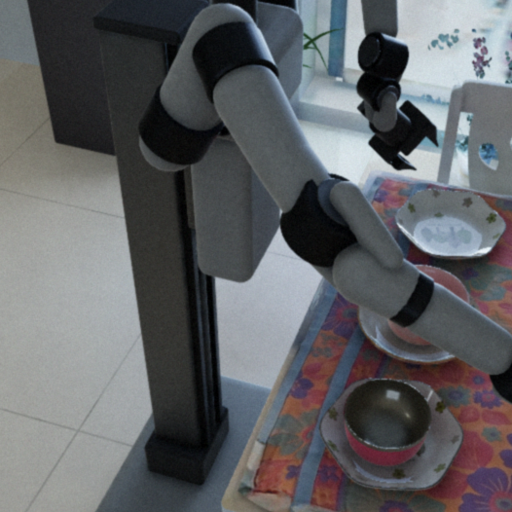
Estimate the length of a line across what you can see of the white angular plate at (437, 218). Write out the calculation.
Real size ~ 20.2 cm
Edges: (396, 224), (505, 224)
Apparent size = 505 - 396 = 109 px
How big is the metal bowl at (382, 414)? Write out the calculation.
Real size ~ 12.7 cm
Edges: (387, 378), (387, 466)
Apparent size = 466 - 378 = 88 px
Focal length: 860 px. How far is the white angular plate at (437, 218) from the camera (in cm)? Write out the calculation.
Depth = focal length * real size / apparent size = 860 * 20.2 / 109 = 159.4 cm
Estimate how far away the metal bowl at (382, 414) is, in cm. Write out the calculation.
Depth = focal length * real size / apparent size = 860 * 12.7 / 88 = 124.1 cm
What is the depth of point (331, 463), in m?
1.206
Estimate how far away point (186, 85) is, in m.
1.035
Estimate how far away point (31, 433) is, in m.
2.119
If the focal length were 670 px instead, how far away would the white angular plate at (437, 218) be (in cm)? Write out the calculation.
Depth = focal length * real size / apparent size = 670 * 20.2 / 109 = 124.2 cm
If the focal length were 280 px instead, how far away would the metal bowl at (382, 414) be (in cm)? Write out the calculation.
Depth = focal length * real size / apparent size = 280 * 12.7 / 88 = 40.4 cm
